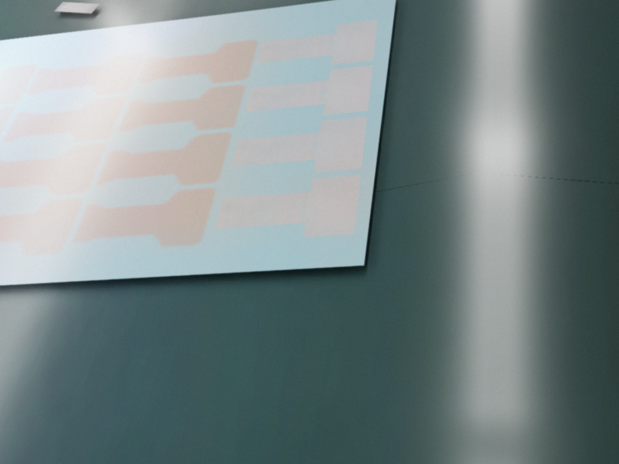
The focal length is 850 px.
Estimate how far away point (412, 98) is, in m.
0.20
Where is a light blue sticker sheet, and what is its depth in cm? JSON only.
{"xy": [153, 128], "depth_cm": 20.6}
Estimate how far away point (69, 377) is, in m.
0.16
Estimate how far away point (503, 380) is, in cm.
14.4
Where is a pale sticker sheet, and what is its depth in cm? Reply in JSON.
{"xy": [346, 95], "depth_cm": 19.9}
